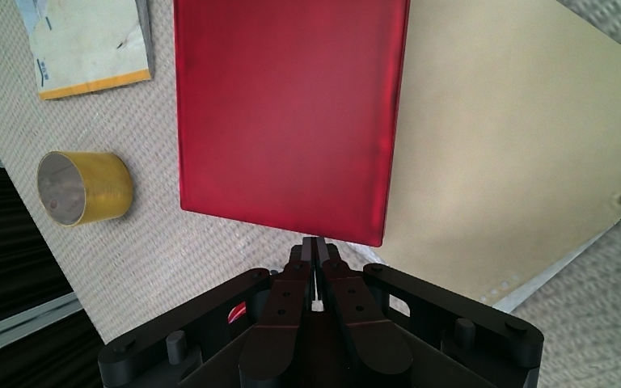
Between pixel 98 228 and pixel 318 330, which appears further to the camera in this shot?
pixel 98 228

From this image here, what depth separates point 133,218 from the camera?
32.2 centimetres

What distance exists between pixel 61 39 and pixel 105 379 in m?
0.44

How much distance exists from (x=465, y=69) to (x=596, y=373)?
258 mm

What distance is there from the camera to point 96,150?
1.076 ft

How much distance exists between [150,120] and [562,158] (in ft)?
1.30

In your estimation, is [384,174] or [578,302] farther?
[578,302]

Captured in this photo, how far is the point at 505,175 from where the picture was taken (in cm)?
18.0

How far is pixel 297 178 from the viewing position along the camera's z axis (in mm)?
147

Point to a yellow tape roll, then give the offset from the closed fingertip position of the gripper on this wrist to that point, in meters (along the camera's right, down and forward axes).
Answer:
[67, 204], offset (-0.320, -0.025, 0.163)

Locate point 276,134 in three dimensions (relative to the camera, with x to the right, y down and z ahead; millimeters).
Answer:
(-21, -37, 148)

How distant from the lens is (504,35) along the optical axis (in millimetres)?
170

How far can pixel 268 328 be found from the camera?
6.2 cm

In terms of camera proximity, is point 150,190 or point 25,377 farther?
point 25,377

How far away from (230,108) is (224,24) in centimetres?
5.1

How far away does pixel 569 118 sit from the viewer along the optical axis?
0.17 meters

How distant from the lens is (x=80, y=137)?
0.33 metres

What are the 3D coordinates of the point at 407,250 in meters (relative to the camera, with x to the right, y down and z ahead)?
(0.085, 0.050, 0.209)
